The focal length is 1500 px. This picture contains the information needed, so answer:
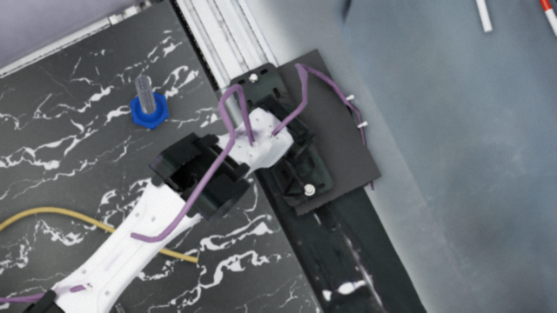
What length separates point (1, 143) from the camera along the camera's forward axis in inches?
81.82

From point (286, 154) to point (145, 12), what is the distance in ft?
1.05

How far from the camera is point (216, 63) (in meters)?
2.12

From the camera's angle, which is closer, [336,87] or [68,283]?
[68,283]

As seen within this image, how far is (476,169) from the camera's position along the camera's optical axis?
209.4 cm

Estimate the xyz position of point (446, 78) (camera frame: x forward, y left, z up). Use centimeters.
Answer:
(211.7, -23.8, 11.0)

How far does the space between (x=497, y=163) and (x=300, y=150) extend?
0.31 meters

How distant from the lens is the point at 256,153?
5.931ft

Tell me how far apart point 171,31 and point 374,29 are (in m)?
0.29

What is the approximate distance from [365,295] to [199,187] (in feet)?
1.85

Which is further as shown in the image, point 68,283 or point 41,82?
point 41,82

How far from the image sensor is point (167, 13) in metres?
2.12

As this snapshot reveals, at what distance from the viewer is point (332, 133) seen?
82.26 inches

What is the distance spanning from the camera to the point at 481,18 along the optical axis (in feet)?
6.98

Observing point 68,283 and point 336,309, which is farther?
point 336,309

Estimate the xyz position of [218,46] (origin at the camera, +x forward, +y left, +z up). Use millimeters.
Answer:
(2117, 86, 156)

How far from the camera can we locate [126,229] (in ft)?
5.38
